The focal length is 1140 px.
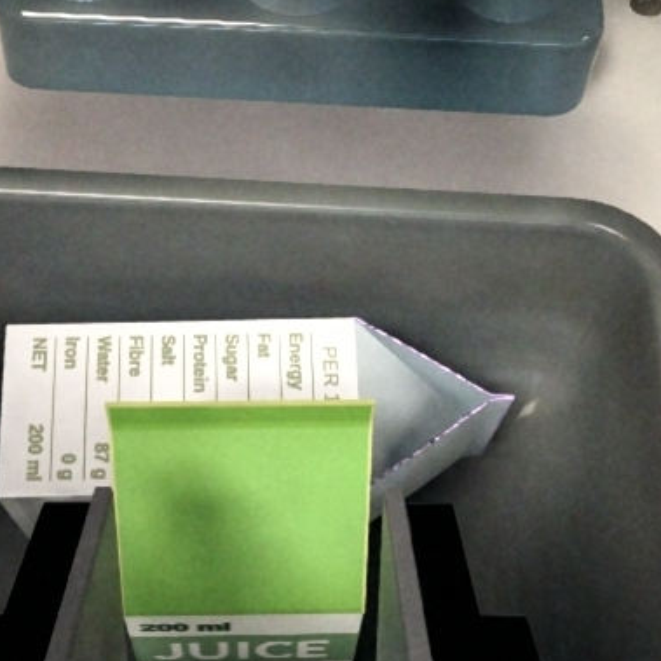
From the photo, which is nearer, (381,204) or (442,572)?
(442,572)

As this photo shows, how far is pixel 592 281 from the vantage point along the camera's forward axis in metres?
0.244

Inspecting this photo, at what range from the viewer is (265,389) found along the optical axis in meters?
0.230

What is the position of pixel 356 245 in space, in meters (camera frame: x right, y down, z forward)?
(0.005, -0.018, 0.240)

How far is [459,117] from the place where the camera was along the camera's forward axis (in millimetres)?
253

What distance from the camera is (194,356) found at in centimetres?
23.2

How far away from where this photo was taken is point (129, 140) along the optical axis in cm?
24.5

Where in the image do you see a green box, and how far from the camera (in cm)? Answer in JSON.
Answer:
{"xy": [245, 555], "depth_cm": 16.5}

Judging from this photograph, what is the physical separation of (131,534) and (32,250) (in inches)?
4.00

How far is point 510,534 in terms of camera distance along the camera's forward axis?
25.7 cm

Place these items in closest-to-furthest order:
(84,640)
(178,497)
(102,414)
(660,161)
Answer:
(84,640) < (178,497) < (102,414) < (660,161)

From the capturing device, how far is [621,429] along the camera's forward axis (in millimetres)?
232

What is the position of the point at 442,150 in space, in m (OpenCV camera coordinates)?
(0.024, -0.038, 0.247)

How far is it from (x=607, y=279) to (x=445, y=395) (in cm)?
4.1

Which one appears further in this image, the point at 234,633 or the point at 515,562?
the point at 515,562

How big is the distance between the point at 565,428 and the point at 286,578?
4.50 inches

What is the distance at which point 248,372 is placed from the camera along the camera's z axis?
231 millimetres

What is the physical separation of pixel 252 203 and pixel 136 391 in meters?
0.045
